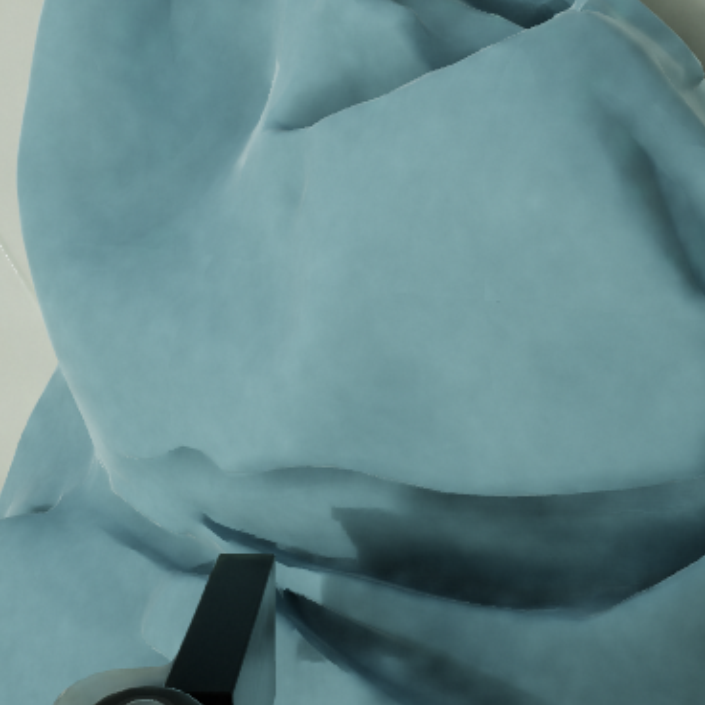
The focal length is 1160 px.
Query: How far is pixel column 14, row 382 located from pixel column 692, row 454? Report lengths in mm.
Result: 256 mm.
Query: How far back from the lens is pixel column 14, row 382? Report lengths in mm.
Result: 347 mm.
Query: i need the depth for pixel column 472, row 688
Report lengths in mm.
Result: 154 mm.
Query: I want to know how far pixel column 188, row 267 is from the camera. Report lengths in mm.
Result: 173 mm.
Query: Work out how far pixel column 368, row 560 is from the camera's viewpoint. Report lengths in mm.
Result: 171 mm.
